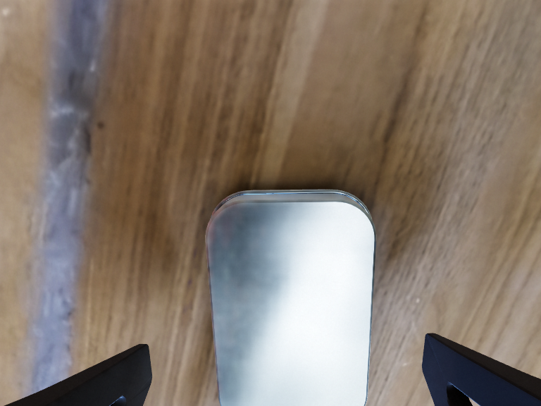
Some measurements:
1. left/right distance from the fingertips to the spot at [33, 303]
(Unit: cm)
Left 11.5 cm
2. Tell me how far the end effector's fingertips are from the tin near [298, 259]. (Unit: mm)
31 mm
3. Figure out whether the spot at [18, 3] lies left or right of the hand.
Left
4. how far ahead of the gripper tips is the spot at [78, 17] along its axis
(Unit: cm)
3.6 cm
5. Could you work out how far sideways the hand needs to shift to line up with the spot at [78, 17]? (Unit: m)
Left 0.076 m
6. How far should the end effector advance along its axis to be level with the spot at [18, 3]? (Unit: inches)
1.4 in
